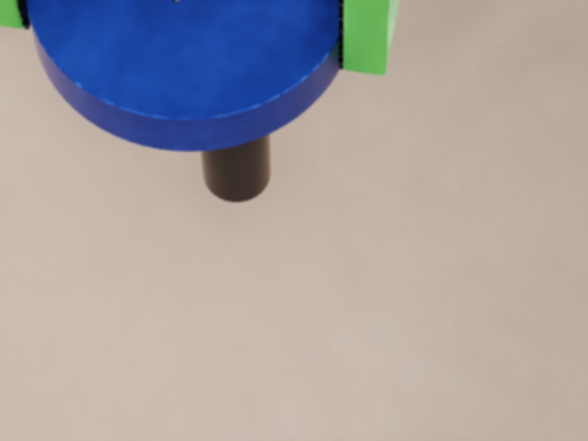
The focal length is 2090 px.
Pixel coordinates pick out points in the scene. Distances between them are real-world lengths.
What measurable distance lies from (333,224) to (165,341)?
4.8cm

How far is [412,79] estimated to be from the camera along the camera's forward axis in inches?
19.79

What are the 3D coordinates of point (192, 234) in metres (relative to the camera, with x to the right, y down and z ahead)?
(-0.024, 0.003, 0.491)

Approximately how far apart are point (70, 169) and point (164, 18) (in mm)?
103

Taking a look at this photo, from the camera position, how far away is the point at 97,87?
390 mm

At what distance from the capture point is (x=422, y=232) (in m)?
0.495

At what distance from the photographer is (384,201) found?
496mm

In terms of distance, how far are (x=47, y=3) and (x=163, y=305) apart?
11.0 cm

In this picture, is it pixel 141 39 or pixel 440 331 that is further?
pixel 440 331

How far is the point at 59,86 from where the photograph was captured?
40.0 centimetres

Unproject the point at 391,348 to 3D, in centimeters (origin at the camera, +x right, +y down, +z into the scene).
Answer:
(2.3, 3.0, 48.9)

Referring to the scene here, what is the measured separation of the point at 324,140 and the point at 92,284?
2.56 inches

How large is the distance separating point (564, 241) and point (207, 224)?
85mm

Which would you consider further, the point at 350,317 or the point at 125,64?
the point at 350,317

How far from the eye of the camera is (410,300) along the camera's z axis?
49.2 centimetres

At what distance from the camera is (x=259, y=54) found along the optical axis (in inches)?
15.47

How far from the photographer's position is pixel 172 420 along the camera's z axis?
18.98 inches

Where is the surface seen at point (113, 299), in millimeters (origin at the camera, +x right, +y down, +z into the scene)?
(-42, 18, 487)

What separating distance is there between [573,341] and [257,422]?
7.7 cm

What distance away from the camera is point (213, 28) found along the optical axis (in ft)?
1.297

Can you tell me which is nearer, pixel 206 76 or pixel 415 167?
pixel 206 76
